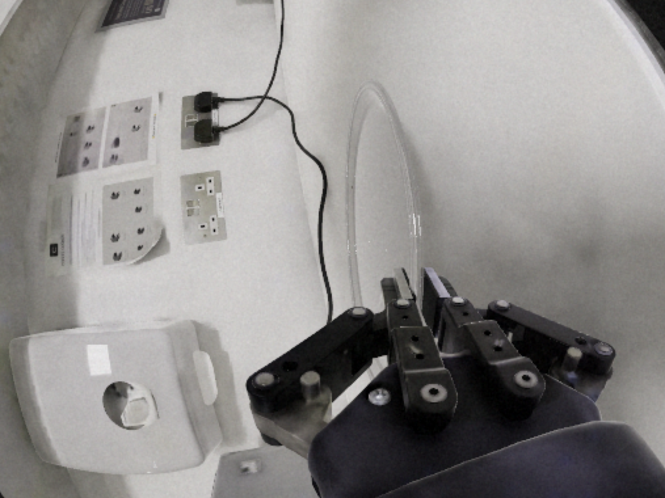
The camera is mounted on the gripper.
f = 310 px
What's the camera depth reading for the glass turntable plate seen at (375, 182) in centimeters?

23.6 centimetres

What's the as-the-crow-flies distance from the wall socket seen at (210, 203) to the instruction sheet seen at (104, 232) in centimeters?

23.6 centimetres

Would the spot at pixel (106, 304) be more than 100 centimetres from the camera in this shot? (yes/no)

No

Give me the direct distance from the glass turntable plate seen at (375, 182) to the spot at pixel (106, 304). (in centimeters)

55.7 centimetres

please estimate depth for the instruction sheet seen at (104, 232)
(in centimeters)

50.4 centimetres

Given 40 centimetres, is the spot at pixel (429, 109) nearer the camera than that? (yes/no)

Yes

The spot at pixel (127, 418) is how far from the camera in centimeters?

35.4 centimetres

